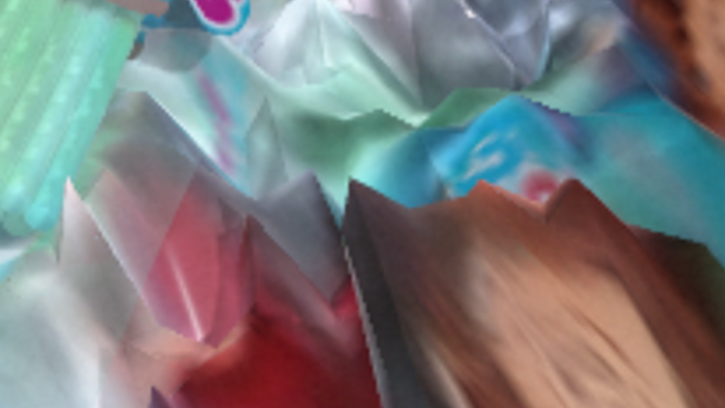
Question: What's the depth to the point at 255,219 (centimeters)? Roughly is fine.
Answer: 31 cm.

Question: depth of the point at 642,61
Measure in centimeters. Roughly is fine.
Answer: 35 cm.

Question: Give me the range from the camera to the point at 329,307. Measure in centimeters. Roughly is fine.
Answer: 31 cm.

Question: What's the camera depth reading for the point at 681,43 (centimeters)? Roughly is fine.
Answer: 36 cm.

